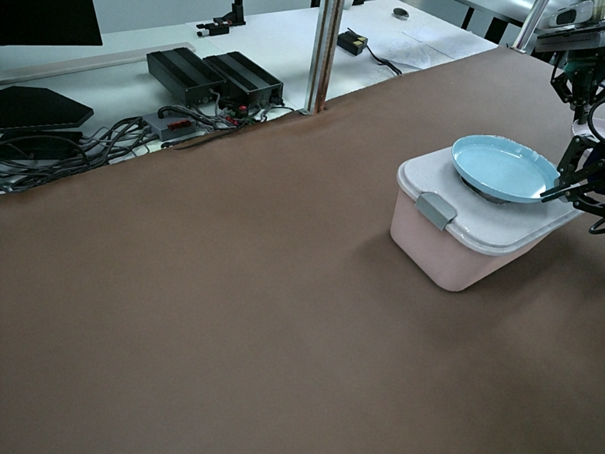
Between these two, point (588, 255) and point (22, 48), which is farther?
point (22, 48)

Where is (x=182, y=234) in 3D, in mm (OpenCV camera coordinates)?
(-223, 15, 715)

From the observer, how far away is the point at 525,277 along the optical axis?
760 millimetres

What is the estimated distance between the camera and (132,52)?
118.3cm

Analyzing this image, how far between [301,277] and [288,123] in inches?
19.10

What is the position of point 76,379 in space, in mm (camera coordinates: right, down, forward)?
(-303, 205, 516)

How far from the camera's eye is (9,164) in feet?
2.498

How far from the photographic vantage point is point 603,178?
520mm

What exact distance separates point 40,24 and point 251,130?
1.651ft

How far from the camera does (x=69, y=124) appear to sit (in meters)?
0.900

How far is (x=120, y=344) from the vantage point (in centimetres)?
55.8

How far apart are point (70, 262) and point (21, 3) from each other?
1.901 feet

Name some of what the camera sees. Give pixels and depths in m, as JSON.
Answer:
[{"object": "blue plate", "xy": [531, 177], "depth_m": 0.677}]

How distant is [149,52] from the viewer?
47.28 inches

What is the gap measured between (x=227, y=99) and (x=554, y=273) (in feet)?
2.897

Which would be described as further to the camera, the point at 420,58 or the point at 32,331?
the point at 420,58

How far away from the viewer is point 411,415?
1.785ft

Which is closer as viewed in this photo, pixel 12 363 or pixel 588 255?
pixel 12 363
